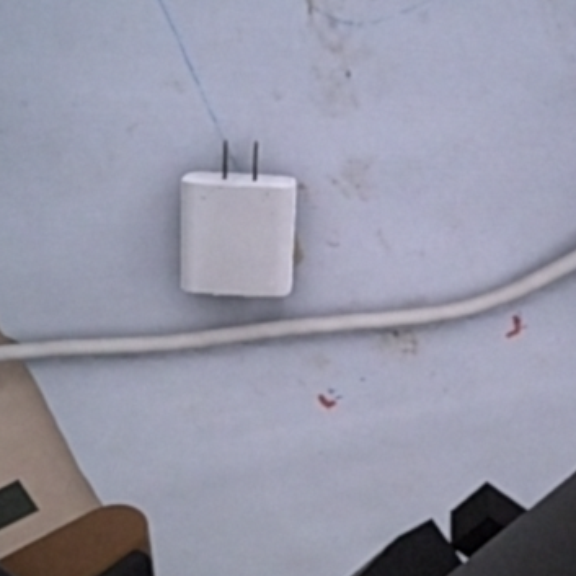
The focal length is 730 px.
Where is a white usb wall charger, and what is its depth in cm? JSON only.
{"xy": [255, 214], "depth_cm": 29.8}
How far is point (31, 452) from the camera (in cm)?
38.3
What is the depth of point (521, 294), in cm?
33.1
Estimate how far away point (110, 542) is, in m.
0.144
